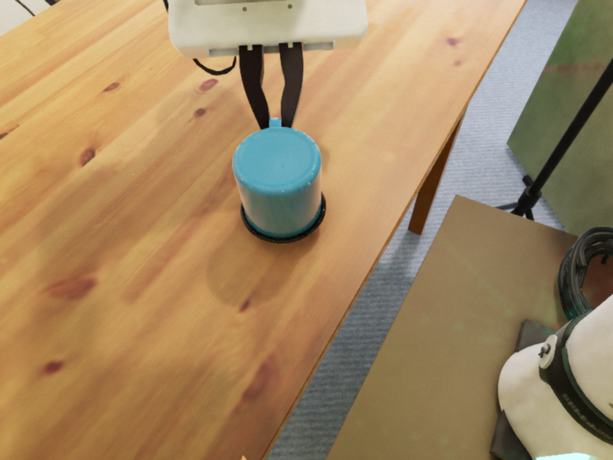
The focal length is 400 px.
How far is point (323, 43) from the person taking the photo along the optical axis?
1.426 feet

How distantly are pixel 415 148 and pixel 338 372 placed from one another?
74.8 centimetres

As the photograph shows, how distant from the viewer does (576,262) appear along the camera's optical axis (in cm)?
54.8

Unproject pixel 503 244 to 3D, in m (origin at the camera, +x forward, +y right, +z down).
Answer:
(0.603, 0.293, 0.022)

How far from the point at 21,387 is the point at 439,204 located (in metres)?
1.244

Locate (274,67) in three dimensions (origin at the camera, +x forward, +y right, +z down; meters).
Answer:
(0.601, -0.048, -0.241)

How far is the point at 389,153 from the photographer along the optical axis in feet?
1.618

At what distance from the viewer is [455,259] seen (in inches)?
23.36

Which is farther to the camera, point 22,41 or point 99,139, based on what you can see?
point 22,41

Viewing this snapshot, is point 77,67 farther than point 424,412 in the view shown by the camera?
Yes

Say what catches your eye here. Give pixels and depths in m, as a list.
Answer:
- mug (265,157): 0.364 m

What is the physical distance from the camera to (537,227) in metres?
0.617

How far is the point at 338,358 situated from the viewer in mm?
1092

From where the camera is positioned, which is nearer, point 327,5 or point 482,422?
point 327,5

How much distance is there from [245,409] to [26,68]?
627mm

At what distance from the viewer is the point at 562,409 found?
0.377 m

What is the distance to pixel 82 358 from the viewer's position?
0.370 meters

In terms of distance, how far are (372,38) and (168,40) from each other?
0.326m
